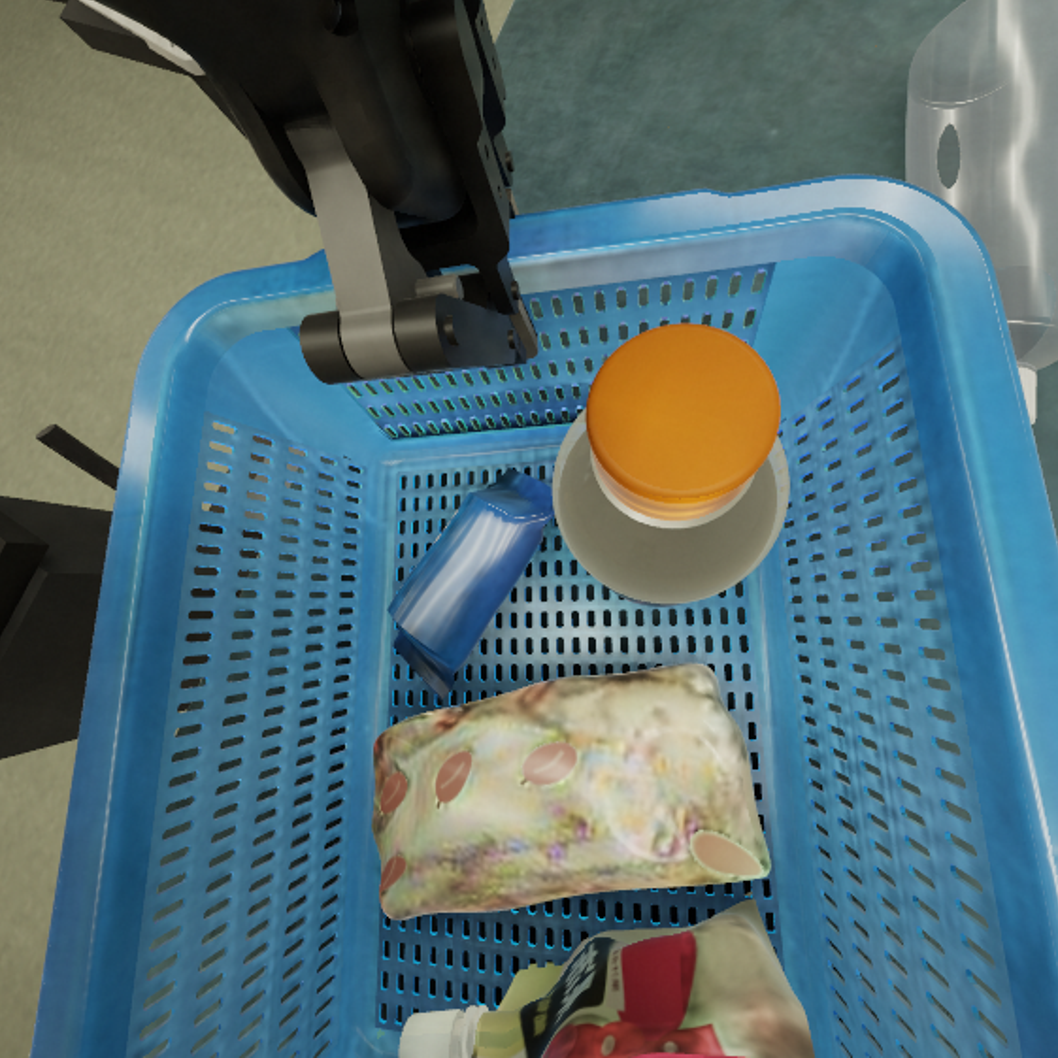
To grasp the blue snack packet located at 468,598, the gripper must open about 0.039 meters.
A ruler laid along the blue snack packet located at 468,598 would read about 0.106 meters.
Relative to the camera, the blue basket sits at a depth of 0.100 meters.
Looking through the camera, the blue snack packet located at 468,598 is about 0.202 meters away.
